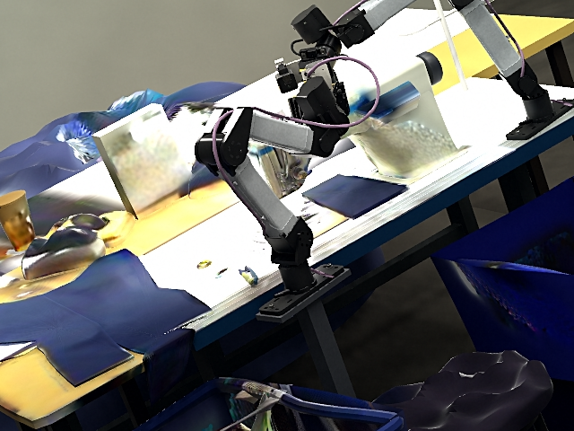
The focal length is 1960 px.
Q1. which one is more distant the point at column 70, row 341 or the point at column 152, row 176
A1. the point at column 152, row 176

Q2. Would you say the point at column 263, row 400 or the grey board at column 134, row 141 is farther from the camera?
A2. the grey board at column 134, row 141

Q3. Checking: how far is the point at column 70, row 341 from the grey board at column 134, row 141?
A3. 0.77 m

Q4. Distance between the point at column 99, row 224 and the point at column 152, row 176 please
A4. 0.19 m

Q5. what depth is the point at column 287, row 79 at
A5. 4.35 m

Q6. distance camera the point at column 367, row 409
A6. 3.84 m

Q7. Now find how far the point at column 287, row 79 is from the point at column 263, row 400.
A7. 0.75 m

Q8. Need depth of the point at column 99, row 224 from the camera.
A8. 4.82 m

